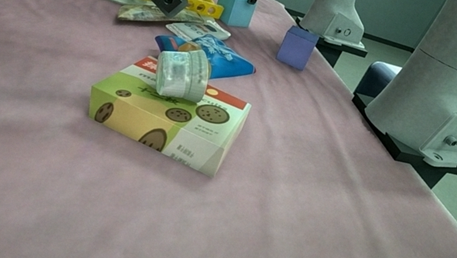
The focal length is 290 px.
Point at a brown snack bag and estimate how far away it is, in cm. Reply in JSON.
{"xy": [142, 13], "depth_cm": 55.8}
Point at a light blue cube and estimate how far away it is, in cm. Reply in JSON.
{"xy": [235, 10], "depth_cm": 72.8}
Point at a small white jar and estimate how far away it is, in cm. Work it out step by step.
Position in the image: (170, 73)
Opposite edges: (177, 96), (186, 52)
Apparent size = √((186 − 177)² + (96 − 52)²) = 45 px
Real size ≈ 4.9 cm
Distance from the camera = focal length × real size / apparent size = 290 × 4.9 / 45 = 31.6 cm
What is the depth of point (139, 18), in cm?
55.3
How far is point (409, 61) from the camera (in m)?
0.49
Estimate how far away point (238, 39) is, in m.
0.68
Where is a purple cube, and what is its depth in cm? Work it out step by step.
Position in the image: (295, 52)
Opposite edges: (282, 41), (311, 54)
Apparent size = √((311 − 282)² + (54 − 41)²) = 32 px
Real size ≈ 6.6 cm
Distance from the camera = focal length × real size / apparent size = 290 × 6.6 / 32 = 59.8 cm
